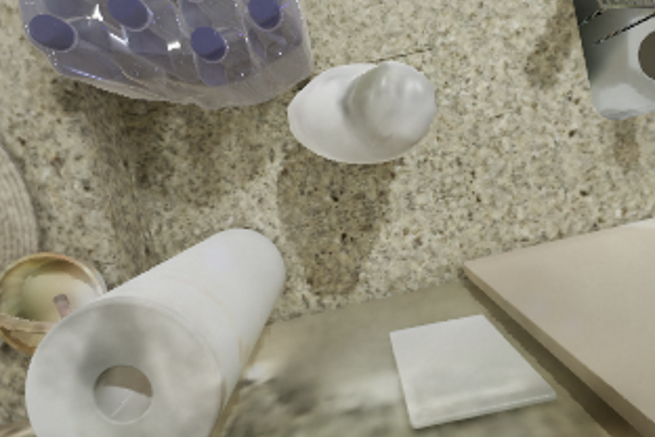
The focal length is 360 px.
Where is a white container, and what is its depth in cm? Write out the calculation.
Location: (330, 114)
Edges: (358, 63), (365, 163)
Size in pixels = √((365 - 358)² + (163 - 63)²) = 100 px
Actual size ≈ 10.4 cm
Depth = focal length × actual size / size in pixels = 360 × 10.4 / 100 = 37.4 cm
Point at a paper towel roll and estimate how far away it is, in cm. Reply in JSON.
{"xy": [156, 377], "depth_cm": 25.3}
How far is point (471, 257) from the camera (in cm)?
54.6
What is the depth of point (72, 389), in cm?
25.1
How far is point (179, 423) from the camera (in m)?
0.254
